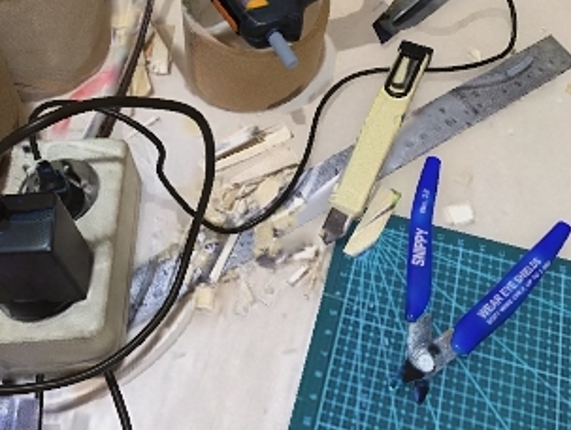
Camera-to-blue flush cutters seen at (x=496, y=314) range? [m] Use a full sentence. The blue flush cutters seen at (x=496, y=314) sit about 0.324 m away.
How far is the steel ruler seen at (x=423, y=131) located from the spot at pixel (x=108, y=274)? [m] Tell me briefly. It comes to 0.195 m.
Hey, which is nearer the camera, the steel ruler seen at (x=423, y=131) or the spot at pixel (x=42, y=270)? Tell me briefly. The spot at pixel (x=42, y=270) is nearer the lens.
please estimate depth for the spot at pixel (x=396, y=70)
[m] Tell me briefly. Roughly 0.385 m from the viewpoint.
Estimate the depth separation of the spot at pixel (x=560, y=44) relative to the spot at pixel (x=424, y=387). [m] Tell me briefly. Approximately 0.106 m.
